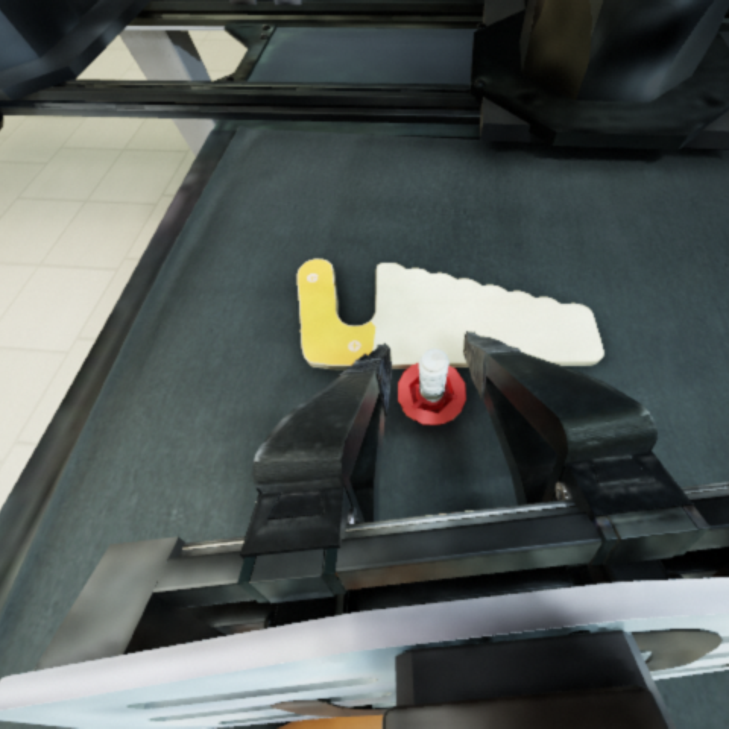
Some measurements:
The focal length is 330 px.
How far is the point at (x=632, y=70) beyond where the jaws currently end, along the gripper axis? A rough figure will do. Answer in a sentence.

Moving straight along its axis, the tool tip reaches the level of the point at (x=632, y=70) after 7 inches.

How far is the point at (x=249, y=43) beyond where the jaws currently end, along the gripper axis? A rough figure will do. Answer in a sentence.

Moving straight along its axis, the tool tip reaches the level of the point at (x=249, y=43) after 15 inches.

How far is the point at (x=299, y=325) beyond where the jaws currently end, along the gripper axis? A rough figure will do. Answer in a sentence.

Moving straight along its axis, the tool tip reaches the level of the point at (x=299, y=325) after 2 inches.

